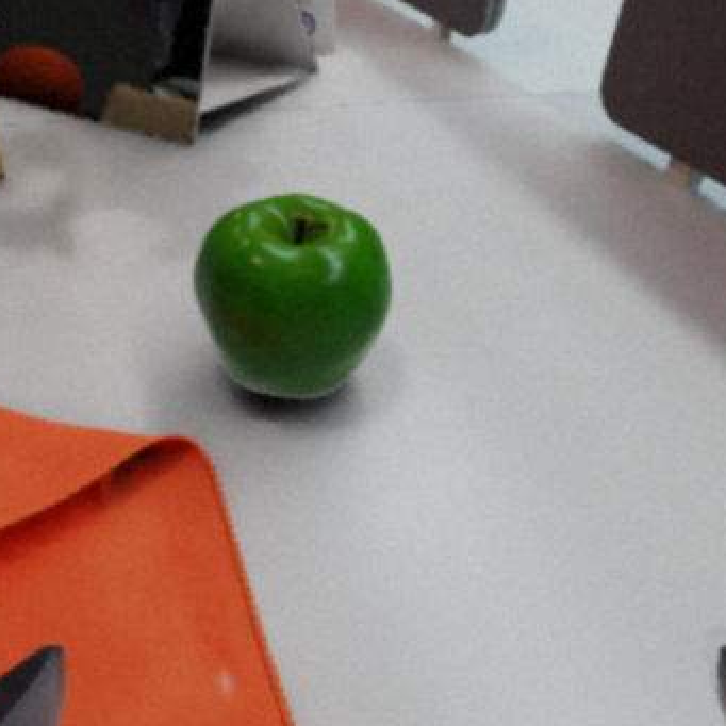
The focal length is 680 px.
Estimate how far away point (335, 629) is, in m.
0.208
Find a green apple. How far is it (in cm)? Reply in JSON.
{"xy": [260, 292], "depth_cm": 24.2}
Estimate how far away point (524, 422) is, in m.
0.288
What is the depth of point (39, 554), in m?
0.218
